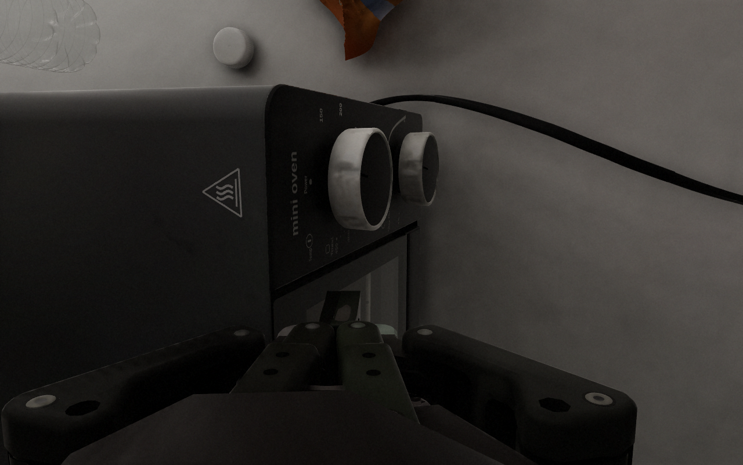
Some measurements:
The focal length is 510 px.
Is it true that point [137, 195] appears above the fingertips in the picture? yes
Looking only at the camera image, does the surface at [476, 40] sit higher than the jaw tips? yes
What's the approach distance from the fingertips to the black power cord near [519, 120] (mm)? ~116 mm
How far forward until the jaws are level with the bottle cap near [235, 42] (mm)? ~199 mm
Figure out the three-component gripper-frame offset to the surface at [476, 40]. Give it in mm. right by 80 mm, up by 132 mm, forward by 173 mm
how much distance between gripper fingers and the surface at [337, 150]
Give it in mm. ~63 mm
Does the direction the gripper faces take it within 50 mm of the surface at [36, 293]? no
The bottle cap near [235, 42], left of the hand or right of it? left
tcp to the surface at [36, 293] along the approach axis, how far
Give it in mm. ~9 mm
